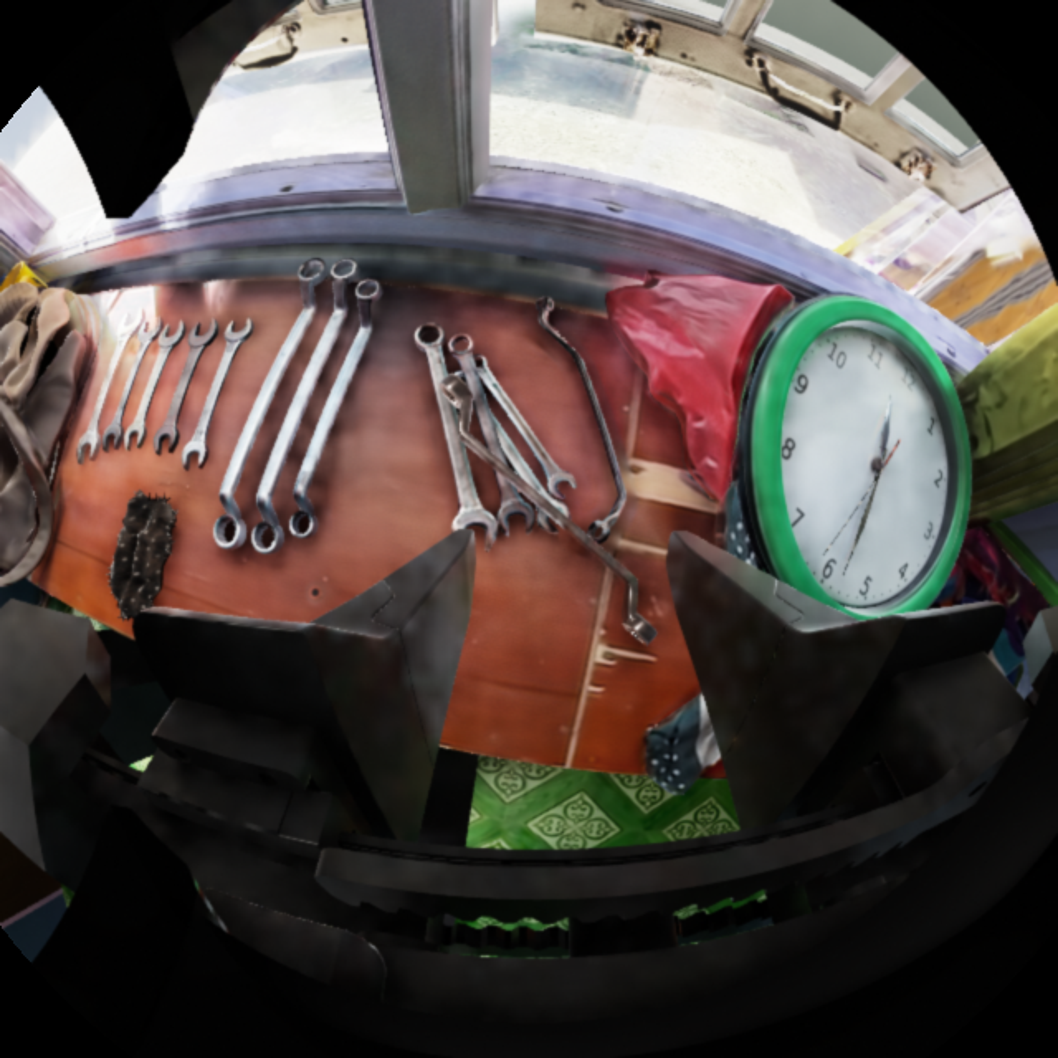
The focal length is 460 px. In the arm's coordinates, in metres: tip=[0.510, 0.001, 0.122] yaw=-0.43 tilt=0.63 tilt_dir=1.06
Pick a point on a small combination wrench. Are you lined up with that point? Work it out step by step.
Small combination wrench: at (548, 465)
Going straight down, the gripper lands at: (530, 576)
Offset right in the image ~ 0.011 m
Offset up in the image ~ 0.074 m
Image right, in the arm's axes = (cos(yaw), sin(yaw)) = (cos(-0.43), sin(-0.43)) = (0.909, -0.417)
Image up, in the arm's axes = (-sin(yaw), cos(yaw)) = (0.417, 0.909)
Move = offset right * image right + offset up * image up = 0.011 * (0.909, -0.417) + 0.074 * (0.417, 0.909) = (0.041, 0.063) m
Goal = tip + move = (0.510, 0.001) + (0.041, 0.063) = (0.551, 0.064) m
Length of the move = sqrt(0.041**2 + 0.063**2) = 0.075 m
Lined up (within 0.02 m)? 0.075 >= 0.02, so no
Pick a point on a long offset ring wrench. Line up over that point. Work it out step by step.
Long offset ring wrench: at (265, 395)
Going straight down, the gripper lands at: (530, 576)
Offset right in the image ~ -0.198 m
Offset up in the image ~ 0.125 m
Image right, in the arm's axes = (cos(yaw), sin(yaw)) = (cos(-0.43), sin(-0.43)) = (0.909, -0.417)
Image up, in the arm's axes = (-sin(yaw), cos(yaw)) = (0.417, 0.909)
Move = offset right * image right + offset up * image up = -0.198 * (0.909, -0.417) + 0.125 * (0.417, 0.909) = (-0.128, 0.196) m
Goal = tip + move = (0.510, 0.001) + (-0.128, 0.196) = (0.382, 0.197) m
Length of the move = sqrt((-0.128)**2 + 0.196**2) = 0.234 m
Lined up before the move (within 0.02 m)? 0.234 >= 0.02, so no
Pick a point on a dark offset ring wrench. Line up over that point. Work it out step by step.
Dark offset ring wrench: at (452, 387)
Going straight down, the gripper lands at: (530, 576)
Offset right in the image ~ -0.053 m
Offset up in the image ~ 0.119 m
Image right, in the arm's axes = (cos(yaw), sin(yaw)) = (cos(-0.43), sin(-0.43)) = (0.909, -0.417)
Image up, in the arm's axes = (-sin(yaw), cos(yaw)) = (0.417, 0.909)
Move = offset right * image right + offset up * image up = -0.053 * (0.909, -0.417) + 0.119 * (0.417, 0.909) = (0.001, 0.130) m
Goal = tip + move = (0.510, 0.001) + (0.001, 0.130) = (0.511, 0.131) m
Length of the move = sqrt(0.001**2 + 0.130**2) = 0.130 m
Lined up before the move (within 0.02 m)? 0.130 >= 0.02, so no
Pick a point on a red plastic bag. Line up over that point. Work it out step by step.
Red plastic bag: at (686, 316)
Going straight down, the gripper lands at: (530, 576)
Offset right in the image ~ 0.095 m
Offset up in the image ~ 0.160 m
Image right, in the arm's axes = (cos(yaw), sin(yaw)) = (cos(-0.43), sin(-0.43)) = (0.909, -0.417)
Image up, in the arm's axes = (-sin(yaw), cos(yaw)) = (0.417, 0.909)
Move = offset right * image right + offset up * image up = 0.095 * (0.909, -0.417) + 0.160 * (0.417, 0.909) = (0.153, 0.106) m
Goal = tip + move = (0.510, 0.001) + (0.153, 0.106) = (0.663, 0.107) m
Length of the move = sqrt(0.153**2 + 0.106**2) = 0.186 m
Lined up before the move (within 0.02 m)? 0.186 >= 0.02, so no
